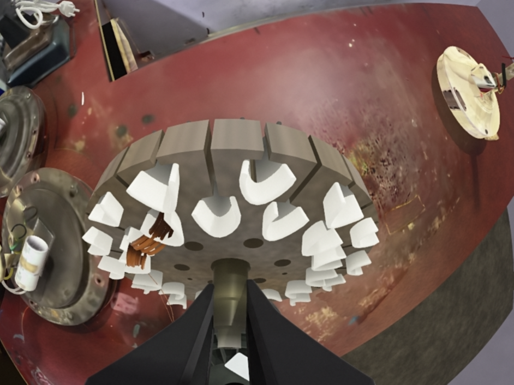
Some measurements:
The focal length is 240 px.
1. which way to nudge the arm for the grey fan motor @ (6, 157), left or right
Left.
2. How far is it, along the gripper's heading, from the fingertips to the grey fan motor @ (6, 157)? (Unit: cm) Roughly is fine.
About 18 centimeters.
